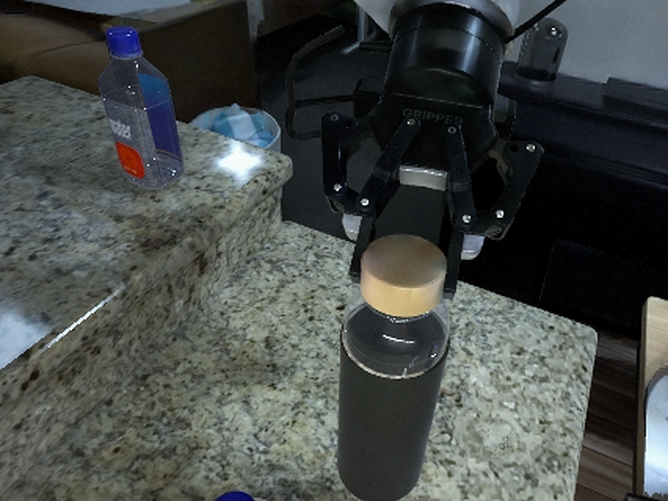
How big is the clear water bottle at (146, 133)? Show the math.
Actual size: about 15.1 cm
Edge pixels: (125, 58), (162, 187)
Size in the image = sqrt((162 - 125)^2 + (187 - 58)^2) = 134 px
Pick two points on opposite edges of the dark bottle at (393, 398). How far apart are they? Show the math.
Actual size: about 6.6 cm
Edge pixels: (338, 390), (435, 405)
Size in the image = sqrt((435 - 338)^2 + (405 - 390)^2) = 98 px
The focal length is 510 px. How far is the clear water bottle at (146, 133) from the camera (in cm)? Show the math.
Depth = focal length * actual size / size in the image = 510 * 15.1 / 134 = 57.5 cm
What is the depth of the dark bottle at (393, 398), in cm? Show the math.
Depth = focal length * actual size / size in the image = 510 * 6.6 / 98 = 34.3 cm
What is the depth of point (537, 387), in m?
0.603
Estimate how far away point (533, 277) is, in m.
1.996
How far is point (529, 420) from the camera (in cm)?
56.8
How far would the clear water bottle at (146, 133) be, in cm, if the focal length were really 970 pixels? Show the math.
Depth = focal length * actual size / size in the image = 970 * 15.1 / 134 = 109.3 cm
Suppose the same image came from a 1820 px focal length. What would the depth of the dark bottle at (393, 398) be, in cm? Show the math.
Depth = focal length * actual size / size in the image = 1820 * 6.6 / 98 = 122.6 cm
